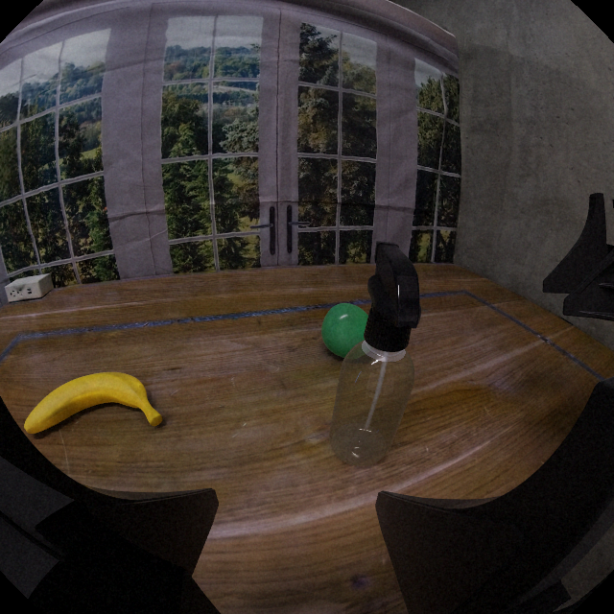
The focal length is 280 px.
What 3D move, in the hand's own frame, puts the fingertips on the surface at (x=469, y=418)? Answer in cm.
The hand-frame displacement from the fingertips to the surface at (x=469, y=418) is 19.3 cm to the right, 7.1 cm down and 15.1 cm forward.
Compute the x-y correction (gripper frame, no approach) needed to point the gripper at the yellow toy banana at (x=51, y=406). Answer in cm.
It's 26.7 cm to the left and 3.4 cm down.
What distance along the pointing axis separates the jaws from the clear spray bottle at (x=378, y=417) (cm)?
Close to 7.9 cm.
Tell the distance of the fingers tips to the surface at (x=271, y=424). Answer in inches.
About 6.4 in from the surface at (x=271, y=424).
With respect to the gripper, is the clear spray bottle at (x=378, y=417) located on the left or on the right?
For the clear spray bottle at (x=378, y=417), it's right.
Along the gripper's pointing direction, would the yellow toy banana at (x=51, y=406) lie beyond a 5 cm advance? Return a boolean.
True
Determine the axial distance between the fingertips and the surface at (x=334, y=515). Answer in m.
Looks like 0.054 m.
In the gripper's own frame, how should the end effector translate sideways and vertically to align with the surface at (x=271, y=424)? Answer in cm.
The sideways and vertical offset from the gripper's axis to the surface at (x=271, y=424) is 3.1 cm to the left and 6.0 cm down.
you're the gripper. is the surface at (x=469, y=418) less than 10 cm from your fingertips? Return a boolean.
False
